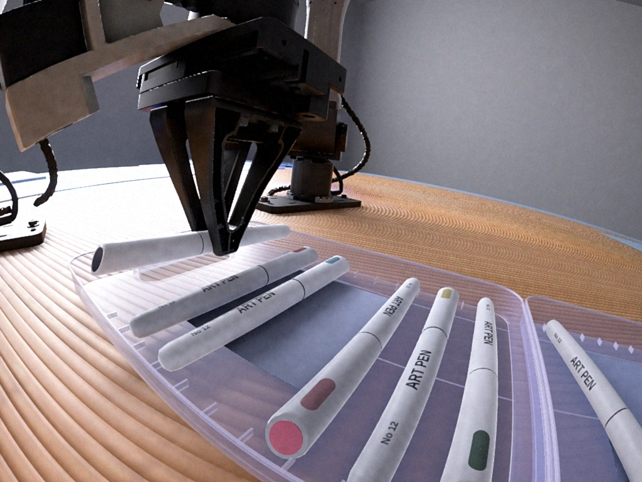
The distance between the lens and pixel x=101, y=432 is 0.055 m.
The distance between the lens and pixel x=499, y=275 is 0.227 m.
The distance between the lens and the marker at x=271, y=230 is 0.182 m.
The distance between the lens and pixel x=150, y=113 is 0.119 m.
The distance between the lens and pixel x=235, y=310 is 0.111 m.
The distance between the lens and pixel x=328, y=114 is 0.363 m.
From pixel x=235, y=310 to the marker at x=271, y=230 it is 0.079 m.
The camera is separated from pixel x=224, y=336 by 0.100 m.
